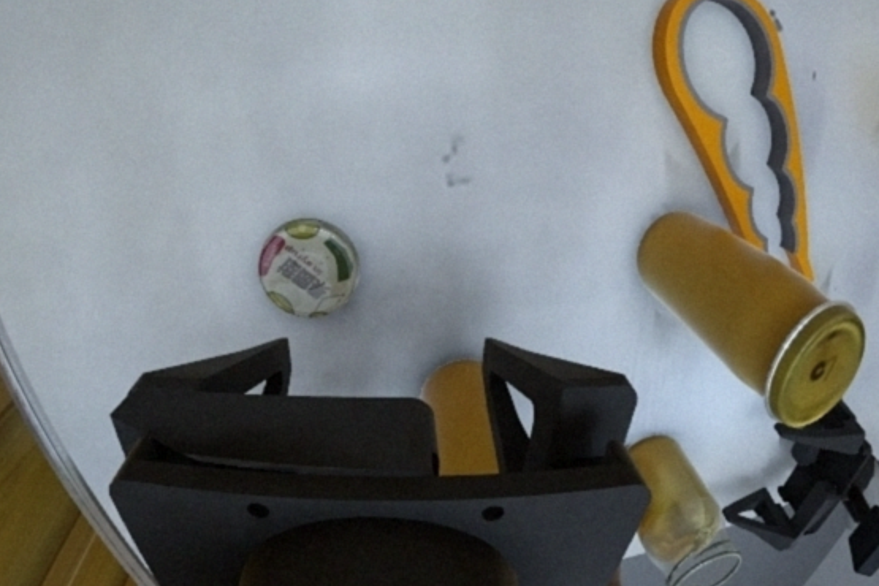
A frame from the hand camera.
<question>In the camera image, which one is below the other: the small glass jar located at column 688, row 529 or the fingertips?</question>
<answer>The small glass jar located at column 688, row 529 appears below the fingertips in the camera image.</answer>
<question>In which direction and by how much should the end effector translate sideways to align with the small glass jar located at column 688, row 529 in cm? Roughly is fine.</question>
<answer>Close to 19 centimeters right.</answer>
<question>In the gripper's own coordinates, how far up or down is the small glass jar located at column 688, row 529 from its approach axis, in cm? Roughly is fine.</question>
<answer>Move the gripper 15 centimeters down.</answer>
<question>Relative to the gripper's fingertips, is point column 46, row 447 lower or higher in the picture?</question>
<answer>Point column 46, row 447 is lower in the picture.</answer>
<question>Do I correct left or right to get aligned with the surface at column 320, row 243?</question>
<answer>It's left for the surface at column 320, row 243.</answer>
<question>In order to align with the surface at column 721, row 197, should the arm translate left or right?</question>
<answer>Right, no doubt.</answer>
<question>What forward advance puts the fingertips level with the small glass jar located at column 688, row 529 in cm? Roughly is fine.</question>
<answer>Around 1 centimeter forward.</answer>
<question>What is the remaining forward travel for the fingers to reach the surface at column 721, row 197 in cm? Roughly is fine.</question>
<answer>Close to 9 centimeters.</answer>
